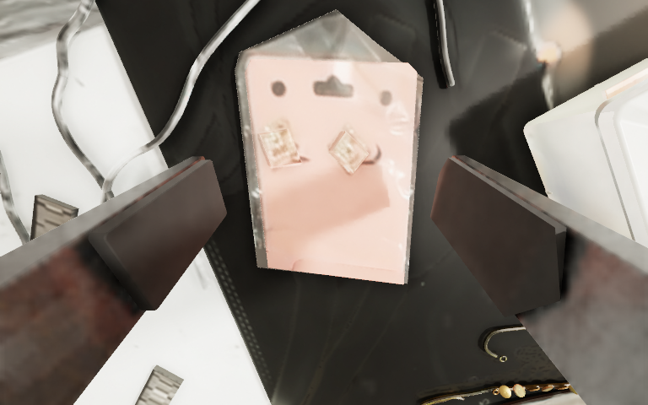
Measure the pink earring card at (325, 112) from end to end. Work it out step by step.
True size ≈ 11.9 cm
Opposite edges: (313, 273), (333, 11)
Apparent size = sqrt((333 - 313)^2 + (273 - 11)^2) = 263 px
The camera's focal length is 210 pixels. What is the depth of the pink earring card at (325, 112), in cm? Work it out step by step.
Depth = focal length * true size / apparent size = 210 * 11.9 / 263 = 9.5 cm
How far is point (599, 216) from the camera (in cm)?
8.4
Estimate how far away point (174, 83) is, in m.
0.097
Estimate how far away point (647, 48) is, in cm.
9.3
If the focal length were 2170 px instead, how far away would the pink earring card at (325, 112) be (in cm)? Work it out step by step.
Depth = focal length * true size / apparent size = 2170 * 11.9 / 263 = 98.2 cm
